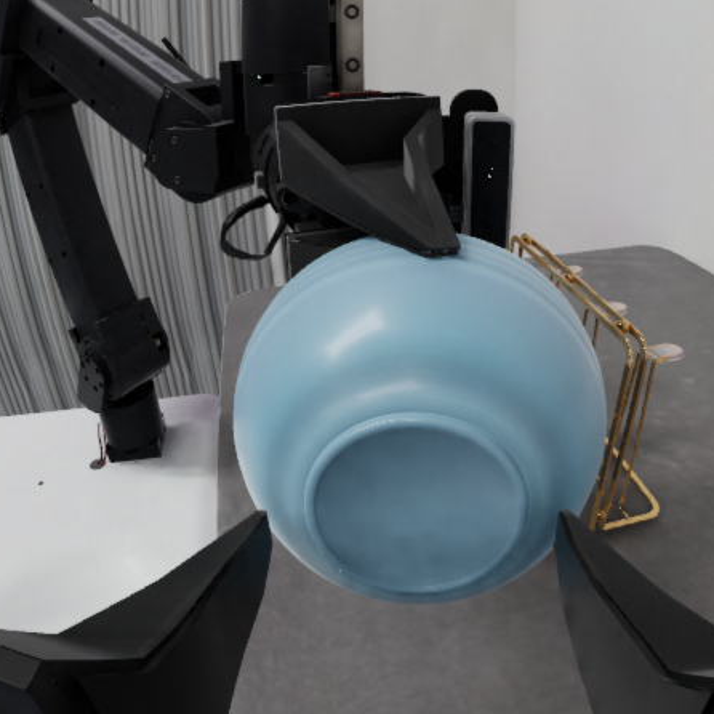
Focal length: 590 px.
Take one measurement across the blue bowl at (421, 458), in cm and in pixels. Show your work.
Physical span ≈ 10.1 cm
Opposite edges: (233, 419), (606, 419)
Span in pixels = 606 - 233 = 373 px
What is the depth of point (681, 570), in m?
0.386
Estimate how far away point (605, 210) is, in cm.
124.1
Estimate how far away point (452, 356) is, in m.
0.132
